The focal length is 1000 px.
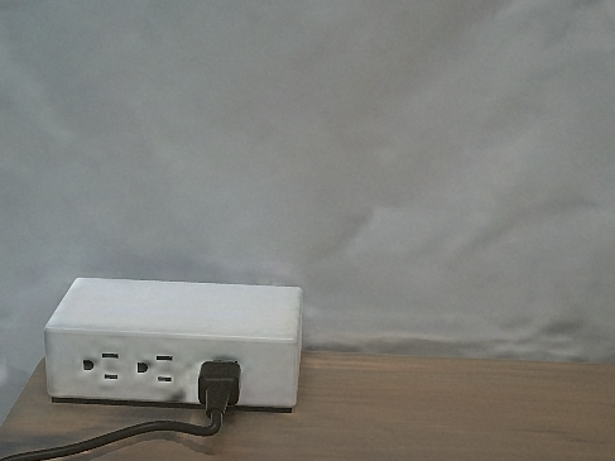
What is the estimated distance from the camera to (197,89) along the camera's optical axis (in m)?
0.562

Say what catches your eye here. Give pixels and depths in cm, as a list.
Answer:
- white power socket box (89,349): 54.8 cm

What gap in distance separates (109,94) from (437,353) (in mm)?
258

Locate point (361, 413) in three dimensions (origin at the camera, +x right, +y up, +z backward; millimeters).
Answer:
(30, -102, -562)

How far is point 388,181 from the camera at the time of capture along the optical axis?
23.19 inches

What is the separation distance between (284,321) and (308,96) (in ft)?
0.414

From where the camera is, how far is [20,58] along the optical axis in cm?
56.3

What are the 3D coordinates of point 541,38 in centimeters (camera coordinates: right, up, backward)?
(12.9, 10.6, -55.3)

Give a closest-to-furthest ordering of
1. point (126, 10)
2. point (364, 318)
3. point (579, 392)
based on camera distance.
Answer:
point (126, 10)
point (579, 392)
point (364, 318)

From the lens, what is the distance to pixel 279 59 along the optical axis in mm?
546

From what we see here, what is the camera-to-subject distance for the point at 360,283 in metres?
0.618

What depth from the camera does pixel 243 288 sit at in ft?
1.971

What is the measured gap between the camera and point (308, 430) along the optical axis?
0.545m

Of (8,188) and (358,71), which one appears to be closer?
(358,71)

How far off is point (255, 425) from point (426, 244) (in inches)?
5.97

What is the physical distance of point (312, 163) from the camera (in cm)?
57.9

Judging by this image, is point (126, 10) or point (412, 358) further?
point (412, 358)

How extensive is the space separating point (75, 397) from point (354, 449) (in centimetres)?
15.8
